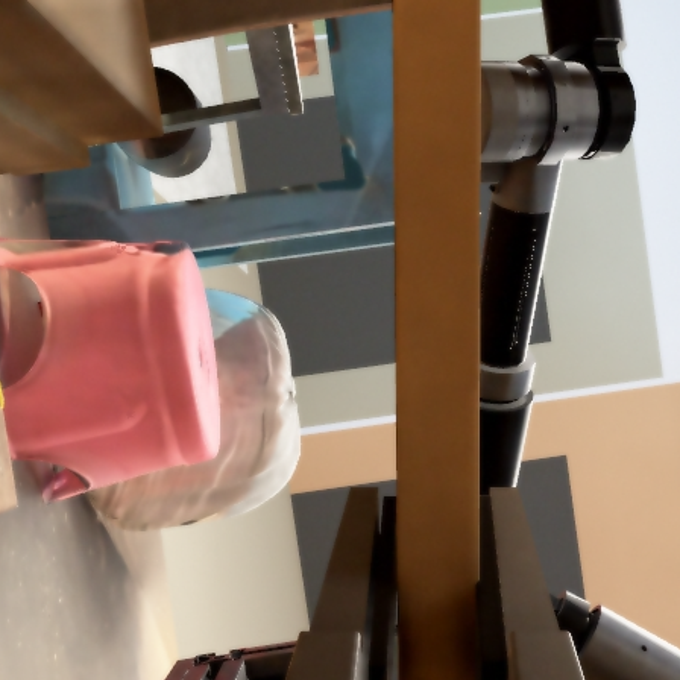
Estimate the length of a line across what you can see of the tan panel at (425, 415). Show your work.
Real span ~ 1.0 cm
Edge pixels: (396, 415), (479, 415)
Span in the image = 479 - 396 = 83 px
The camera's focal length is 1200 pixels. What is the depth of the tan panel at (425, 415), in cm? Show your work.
Distance from the camera = focal length * real span / span in the image = 1200 * 1.0 / 83 = 14.5 cm
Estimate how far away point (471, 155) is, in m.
0.141
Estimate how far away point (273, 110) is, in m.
1.353
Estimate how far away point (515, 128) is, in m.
0.604
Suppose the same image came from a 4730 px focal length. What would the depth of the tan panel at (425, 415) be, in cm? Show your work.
Distance from the camera = focal length * real span / span in the image = 4730 * 1.0 / 83 = 57.0 cm
